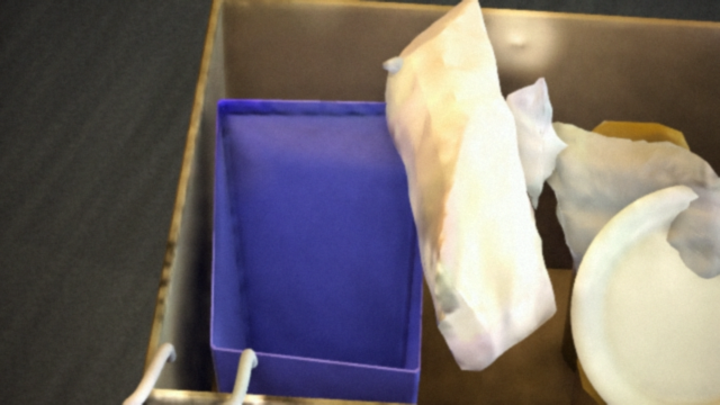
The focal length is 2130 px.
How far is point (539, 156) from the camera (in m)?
1.420
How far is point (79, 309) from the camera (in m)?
2.649
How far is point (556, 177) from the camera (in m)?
1.428
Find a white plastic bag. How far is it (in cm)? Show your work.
Position in the image: (460, 179)
Opposite edges: (409, 201), (523, 173)
Size in pixels = √((523 - 409)² + (201 - 173)²) = 117 px
Real size ≈ 7.6 cm
Depth = focal length · real size / size in pixels = 2130 · 7.6 / 117 = 138.4 cm
